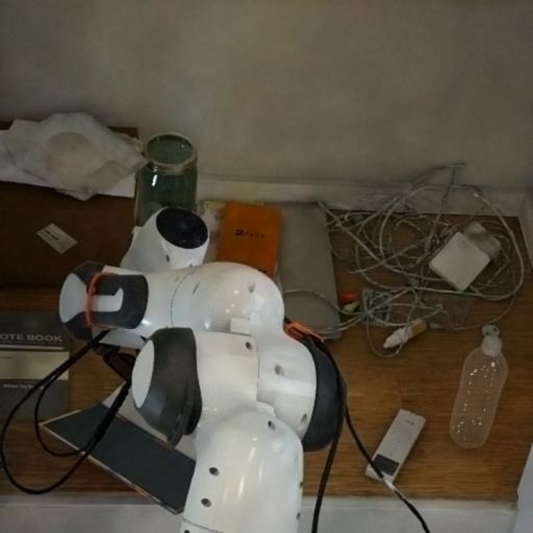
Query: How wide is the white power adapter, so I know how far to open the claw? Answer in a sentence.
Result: I'd put it at 7 cm.
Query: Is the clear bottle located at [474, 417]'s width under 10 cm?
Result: Yep.
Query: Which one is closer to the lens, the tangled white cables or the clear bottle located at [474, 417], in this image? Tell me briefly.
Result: Looks like the clear bottle.
